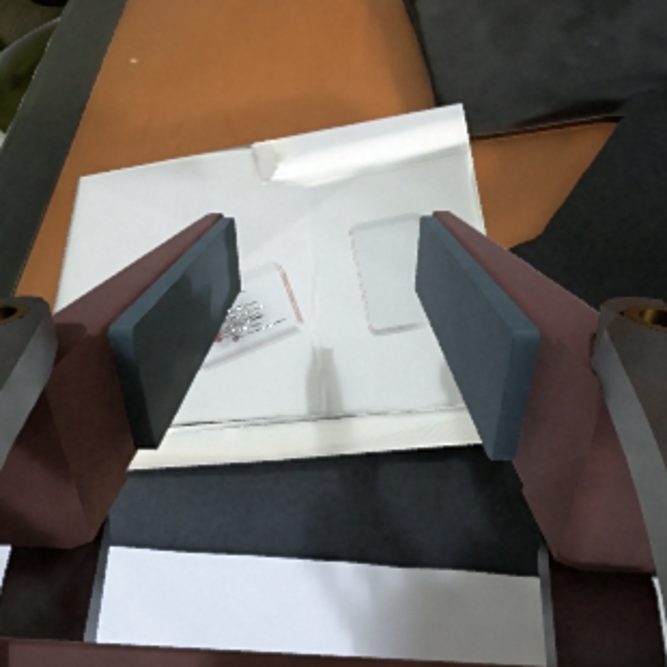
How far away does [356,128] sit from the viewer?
0.212m

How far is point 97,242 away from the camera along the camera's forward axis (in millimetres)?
211

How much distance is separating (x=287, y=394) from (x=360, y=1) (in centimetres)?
32.9

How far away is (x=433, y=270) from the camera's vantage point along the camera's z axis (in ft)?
0.295

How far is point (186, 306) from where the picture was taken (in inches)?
2.75

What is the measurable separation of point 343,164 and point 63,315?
181 mm

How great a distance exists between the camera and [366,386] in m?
0.177

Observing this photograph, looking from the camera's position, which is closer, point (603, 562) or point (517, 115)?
point (603, 562)

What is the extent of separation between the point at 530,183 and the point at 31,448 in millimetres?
279

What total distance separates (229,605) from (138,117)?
327mm

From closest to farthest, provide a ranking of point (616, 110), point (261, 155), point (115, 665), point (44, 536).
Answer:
point (115, 665) < point (44, 536) < point (261, 155) < point (616, 110)

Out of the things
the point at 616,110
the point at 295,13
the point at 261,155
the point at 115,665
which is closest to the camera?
the point at 115,665

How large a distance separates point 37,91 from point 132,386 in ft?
1.383

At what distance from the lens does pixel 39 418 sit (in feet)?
0.135

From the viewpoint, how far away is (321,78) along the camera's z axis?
0.990 ft

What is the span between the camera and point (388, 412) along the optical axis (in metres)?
0.175

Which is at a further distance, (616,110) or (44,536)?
(616,110)

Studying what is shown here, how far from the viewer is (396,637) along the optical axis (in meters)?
0.191

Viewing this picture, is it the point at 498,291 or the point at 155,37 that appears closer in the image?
the point at 498,291

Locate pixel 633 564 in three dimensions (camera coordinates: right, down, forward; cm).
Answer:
(3.0, 2.3, 4.9)

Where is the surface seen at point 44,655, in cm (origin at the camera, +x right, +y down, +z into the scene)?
(-1.3, 1.5, 2.1)

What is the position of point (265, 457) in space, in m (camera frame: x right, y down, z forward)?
(-0.030, 0.050, 0.186)

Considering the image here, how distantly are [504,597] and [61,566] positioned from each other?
0.625 feet
